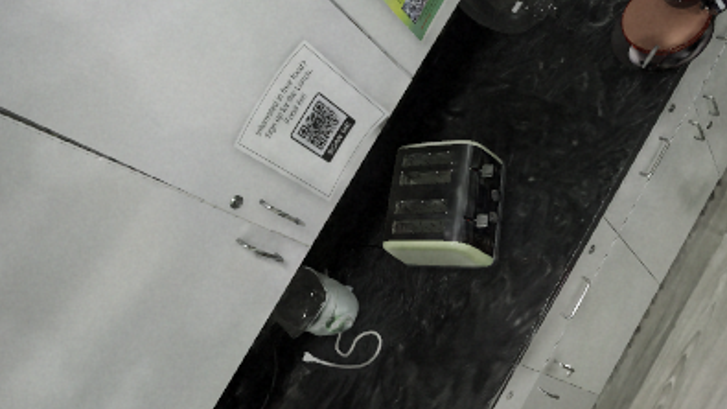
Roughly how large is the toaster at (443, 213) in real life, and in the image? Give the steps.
Physical size ≈ 30.5 cm
Edge pixels: (439, 266), (450, 142)
Apparent size = √((450 - 439)² + (266 - 142)²) = 124 px
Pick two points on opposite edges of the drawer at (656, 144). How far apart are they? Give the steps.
Physical size ≈ 38.8 cm
Edge pixels: (611, 224), (688, 89)
Apparent size = √((688 - 611)² + (224 - 89)²) = 155 px
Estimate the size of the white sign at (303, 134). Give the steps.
Physical size ≈ 20.3 cm
Edge pixels: (279, 171), (344, 75)
Apparent size = √((344 - 279)² + (171 - 75)²) = 116 px
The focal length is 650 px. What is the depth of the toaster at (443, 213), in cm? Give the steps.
Distance = focal length · physical size / apparent size = 650 · 30.5 / 124 = 159.9 cm
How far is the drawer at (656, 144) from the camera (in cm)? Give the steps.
Distance = focal length · physical size / apparent size = 650 · 38.8 / 155 = 162.7 cm
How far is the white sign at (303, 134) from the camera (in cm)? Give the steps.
Distance = focal length · physical size / apparent size = 650 · 20.3 / 116 = 113.8 cm
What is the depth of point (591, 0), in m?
1.702
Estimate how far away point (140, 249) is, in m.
1.009
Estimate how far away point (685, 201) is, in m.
1.929
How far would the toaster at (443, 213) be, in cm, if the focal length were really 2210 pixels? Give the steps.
Distance = focal length · physical size / apparent size = 2210 · 30.5 / 124 = 543.6 cm
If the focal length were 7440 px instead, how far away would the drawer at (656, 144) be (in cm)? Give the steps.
Distance = focal length · physical size / apparent size = 7440 · 38.8 / 155 = 1862.4 cm
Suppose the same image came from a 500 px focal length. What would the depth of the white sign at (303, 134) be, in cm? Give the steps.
Distance = focal length · physical size / apparent size = 500 · 20.3 / 116 = 87.5 cm
